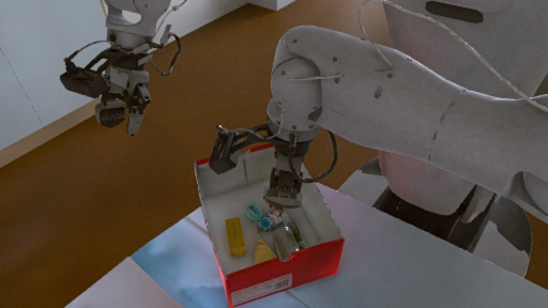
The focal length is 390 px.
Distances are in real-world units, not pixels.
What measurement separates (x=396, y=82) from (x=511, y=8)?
0.164m

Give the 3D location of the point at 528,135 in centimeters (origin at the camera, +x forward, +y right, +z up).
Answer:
(31.8, 20.7, 1.5)

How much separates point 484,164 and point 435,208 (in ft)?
1.534

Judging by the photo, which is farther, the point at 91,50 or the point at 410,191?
the point at 91,50

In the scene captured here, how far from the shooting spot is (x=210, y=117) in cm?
226.3

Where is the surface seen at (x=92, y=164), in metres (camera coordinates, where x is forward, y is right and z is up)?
(1.995, -0.929, -0.052)

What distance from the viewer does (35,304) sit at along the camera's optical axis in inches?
57.12

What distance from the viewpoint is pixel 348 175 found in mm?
1896

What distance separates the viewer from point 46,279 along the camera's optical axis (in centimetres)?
152.4

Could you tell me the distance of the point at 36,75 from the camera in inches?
76.42

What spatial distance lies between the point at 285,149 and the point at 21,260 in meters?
1.528

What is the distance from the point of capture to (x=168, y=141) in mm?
2111

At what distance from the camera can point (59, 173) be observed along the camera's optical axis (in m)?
1.949

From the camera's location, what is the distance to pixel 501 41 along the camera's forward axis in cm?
46.6

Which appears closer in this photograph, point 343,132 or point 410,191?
point 343,132

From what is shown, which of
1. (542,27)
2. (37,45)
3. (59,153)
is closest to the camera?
(542,27)

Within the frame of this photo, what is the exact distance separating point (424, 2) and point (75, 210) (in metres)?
1.749

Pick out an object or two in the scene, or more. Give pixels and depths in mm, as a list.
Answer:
- small yellow box (236, 236): 732 mm
